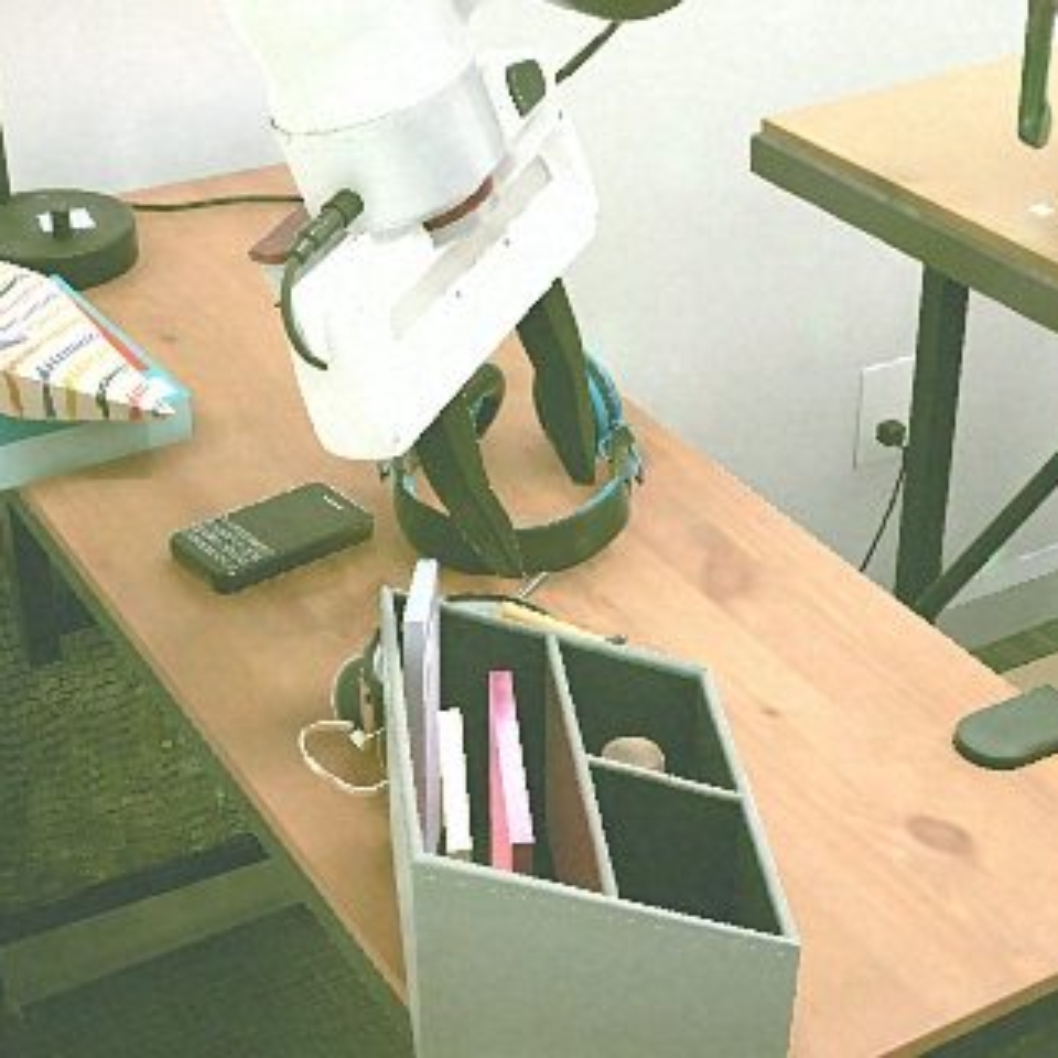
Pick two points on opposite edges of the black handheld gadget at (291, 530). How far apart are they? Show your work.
Real size: about 10.1 cm
Opposite edges: (185, 569), (358, 506)
Size in the image = sqrt((358 - 185)^2 + (569 - 506)^2) = 184 px
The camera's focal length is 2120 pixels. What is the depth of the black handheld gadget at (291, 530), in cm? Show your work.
Depth = focal length * real size / size in the image = 2120 * 10.1 / 184 = 116.4 cm
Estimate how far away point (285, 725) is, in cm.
100.1
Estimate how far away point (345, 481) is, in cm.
120.3
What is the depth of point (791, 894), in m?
0.905
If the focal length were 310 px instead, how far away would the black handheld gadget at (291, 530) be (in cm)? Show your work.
Depth = focal length * real size / size in the image = 310 * 10.1 / 184 = 17.0 cm
